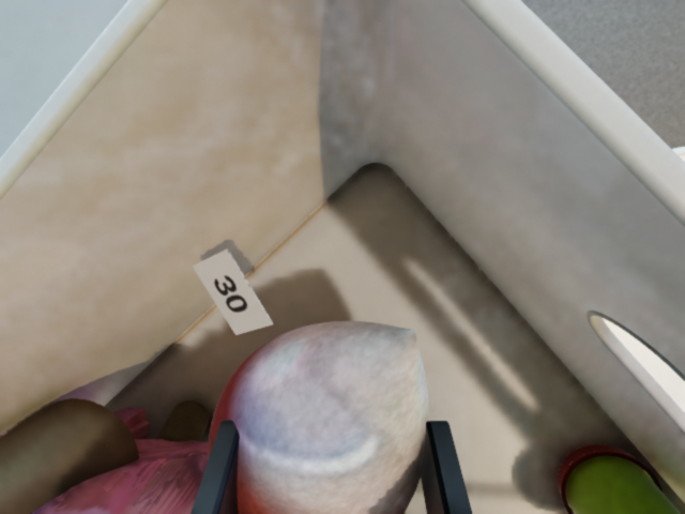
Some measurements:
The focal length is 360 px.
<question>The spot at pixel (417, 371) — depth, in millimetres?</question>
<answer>roughly 98 mm</answer>
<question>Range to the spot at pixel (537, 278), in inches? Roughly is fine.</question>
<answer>roughly 4 in</answer>
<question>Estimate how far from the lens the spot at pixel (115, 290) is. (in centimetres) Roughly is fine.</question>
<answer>roughly 12 cm</answer>
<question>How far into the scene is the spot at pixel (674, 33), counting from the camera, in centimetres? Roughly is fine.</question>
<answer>roughly 108 cm</answer>
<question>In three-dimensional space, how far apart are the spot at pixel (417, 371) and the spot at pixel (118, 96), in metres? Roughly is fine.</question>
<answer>roughly 0.09 m</answer>
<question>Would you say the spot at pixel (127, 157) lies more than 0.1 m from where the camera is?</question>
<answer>no</answer>
